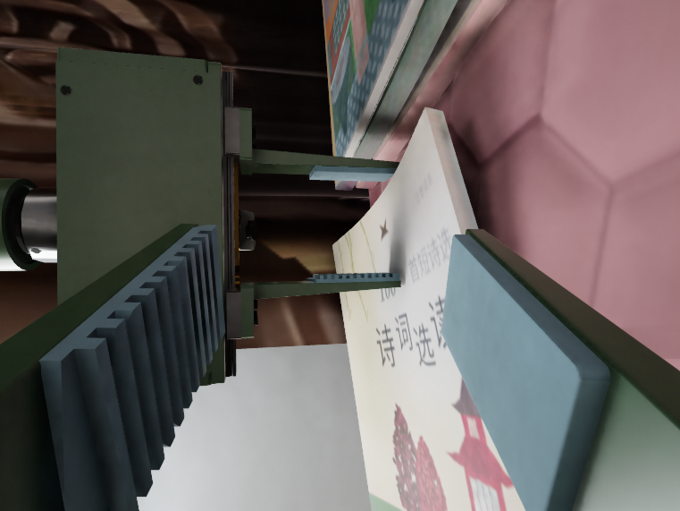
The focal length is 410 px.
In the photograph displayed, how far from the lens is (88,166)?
18.4 centimetres

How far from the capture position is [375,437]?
0.281 meters

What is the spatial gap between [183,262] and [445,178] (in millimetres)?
121

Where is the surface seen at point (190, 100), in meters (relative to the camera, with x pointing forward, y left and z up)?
(0.193, 0.070, 0.073)

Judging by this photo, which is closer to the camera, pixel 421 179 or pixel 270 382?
pixel 421 179

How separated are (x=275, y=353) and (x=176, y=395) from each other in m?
0.460

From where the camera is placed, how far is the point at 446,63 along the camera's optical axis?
0.182m

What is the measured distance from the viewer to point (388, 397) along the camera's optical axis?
26.1 centimetres

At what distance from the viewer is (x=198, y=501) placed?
45.3 centimetres

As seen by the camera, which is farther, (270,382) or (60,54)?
(270,382)

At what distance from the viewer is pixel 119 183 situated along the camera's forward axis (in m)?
0.186

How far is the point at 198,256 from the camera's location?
0.231 ft

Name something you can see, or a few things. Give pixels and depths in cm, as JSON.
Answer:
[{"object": "book", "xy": [397, 85], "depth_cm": 19.9}]

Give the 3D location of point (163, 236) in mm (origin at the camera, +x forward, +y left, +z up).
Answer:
(73, 31, 3)

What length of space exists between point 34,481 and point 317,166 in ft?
0.628

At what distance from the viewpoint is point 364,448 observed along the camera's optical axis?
0.984ft

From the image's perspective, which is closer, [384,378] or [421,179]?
[421,179]

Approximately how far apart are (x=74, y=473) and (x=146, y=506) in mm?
506
